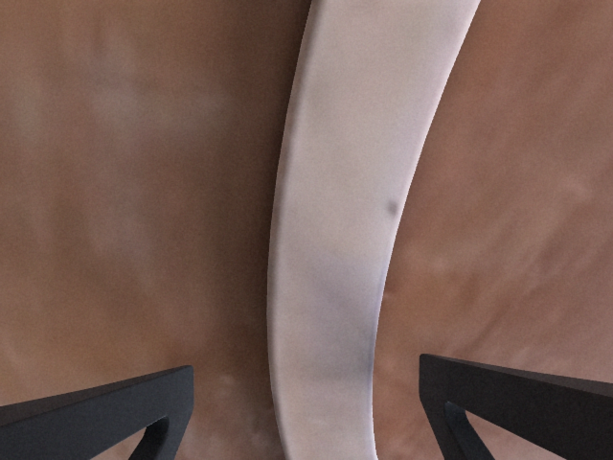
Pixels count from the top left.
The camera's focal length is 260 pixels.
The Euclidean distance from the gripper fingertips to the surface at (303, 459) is 0.04 metres.
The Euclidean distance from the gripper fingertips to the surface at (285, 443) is 0.03 metres.
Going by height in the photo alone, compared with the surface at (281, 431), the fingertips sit higher.
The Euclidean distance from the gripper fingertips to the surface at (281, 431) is 0.03 metres.
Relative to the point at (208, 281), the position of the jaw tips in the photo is lower.
